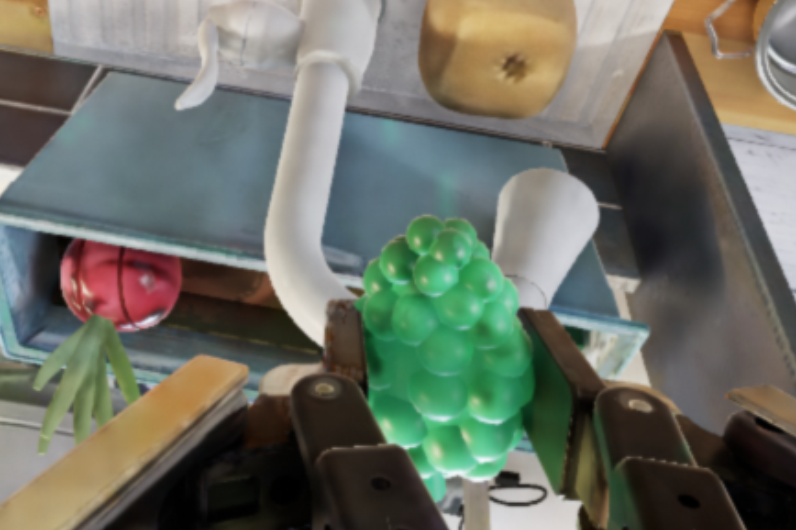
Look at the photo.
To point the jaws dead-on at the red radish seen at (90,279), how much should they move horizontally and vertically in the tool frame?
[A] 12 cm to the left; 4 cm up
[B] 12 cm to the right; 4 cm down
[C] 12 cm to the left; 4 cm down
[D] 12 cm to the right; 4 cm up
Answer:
C
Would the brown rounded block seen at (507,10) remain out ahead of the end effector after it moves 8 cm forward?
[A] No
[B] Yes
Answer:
B
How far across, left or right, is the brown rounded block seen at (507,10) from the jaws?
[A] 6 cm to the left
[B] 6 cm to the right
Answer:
B
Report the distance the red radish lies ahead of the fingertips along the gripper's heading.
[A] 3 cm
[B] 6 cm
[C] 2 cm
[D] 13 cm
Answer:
D
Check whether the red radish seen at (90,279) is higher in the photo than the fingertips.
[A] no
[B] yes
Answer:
B
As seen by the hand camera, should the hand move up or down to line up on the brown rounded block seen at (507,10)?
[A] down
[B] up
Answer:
B
